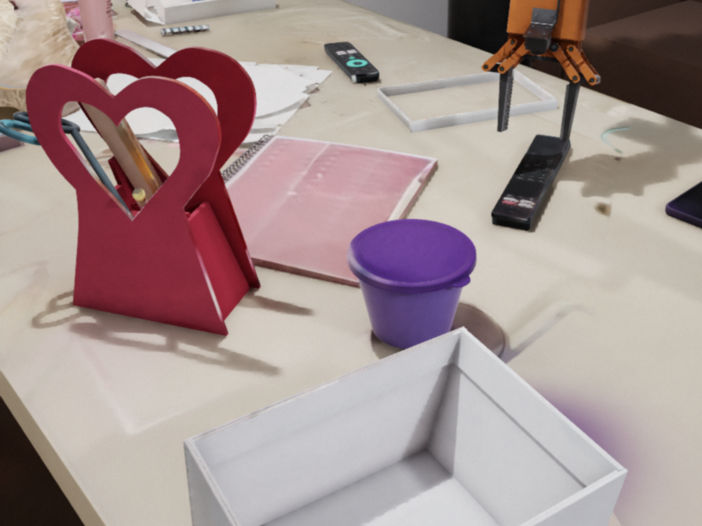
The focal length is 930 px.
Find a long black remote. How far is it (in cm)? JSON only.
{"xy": [521, 187], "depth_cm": 106.0}
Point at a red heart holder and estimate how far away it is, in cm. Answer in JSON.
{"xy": [190, 288], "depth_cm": 81.7}
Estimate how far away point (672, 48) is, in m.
2.623
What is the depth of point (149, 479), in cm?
67.1
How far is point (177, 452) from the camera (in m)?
0.695
